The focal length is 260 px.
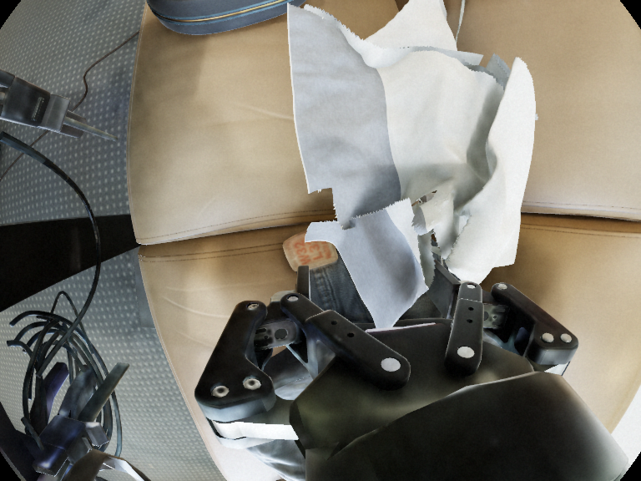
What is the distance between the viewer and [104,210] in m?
0.631

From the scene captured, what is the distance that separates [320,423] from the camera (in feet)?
0.185

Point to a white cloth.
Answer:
[399,139]

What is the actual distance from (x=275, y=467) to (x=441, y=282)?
409mm

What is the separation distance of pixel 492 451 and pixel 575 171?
0.372 m

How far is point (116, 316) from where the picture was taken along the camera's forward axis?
0.674 m

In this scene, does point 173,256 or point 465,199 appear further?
point 173,256

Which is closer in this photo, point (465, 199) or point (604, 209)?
point (465, 199)

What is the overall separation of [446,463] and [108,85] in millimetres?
1056

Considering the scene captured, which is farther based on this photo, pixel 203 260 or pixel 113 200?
pixel 113 200

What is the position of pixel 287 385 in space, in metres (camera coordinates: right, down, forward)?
(-0.037, 0.162, 0.264)

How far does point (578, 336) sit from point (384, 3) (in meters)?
0.659

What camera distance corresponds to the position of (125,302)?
2.240 ft

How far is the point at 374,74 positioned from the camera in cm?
20.6

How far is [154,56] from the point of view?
0.879ft

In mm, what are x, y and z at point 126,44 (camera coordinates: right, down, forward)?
(-672, -677, 558)

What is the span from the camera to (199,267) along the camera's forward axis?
32.7 centimetres

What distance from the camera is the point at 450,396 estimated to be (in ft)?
0.124
